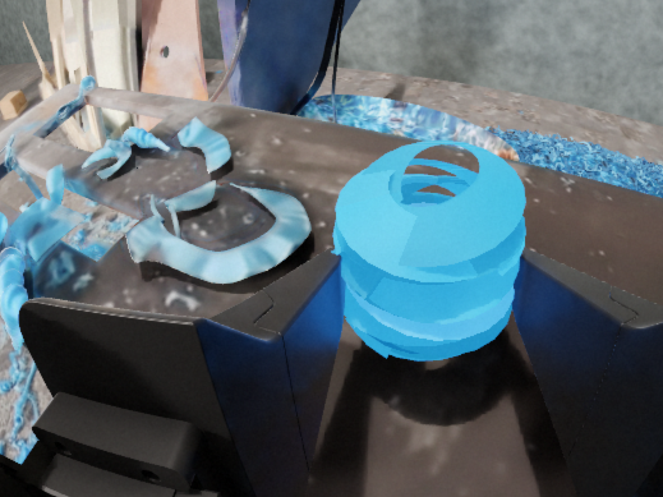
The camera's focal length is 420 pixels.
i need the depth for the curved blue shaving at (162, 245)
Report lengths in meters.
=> About 0.16 meters
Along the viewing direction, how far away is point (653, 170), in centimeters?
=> About 91 centimeters
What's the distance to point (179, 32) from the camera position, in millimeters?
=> About 872 millimeters
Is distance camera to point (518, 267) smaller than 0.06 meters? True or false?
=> False
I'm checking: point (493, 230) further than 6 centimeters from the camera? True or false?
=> True
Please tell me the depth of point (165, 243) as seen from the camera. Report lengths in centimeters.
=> About 16 centimeters
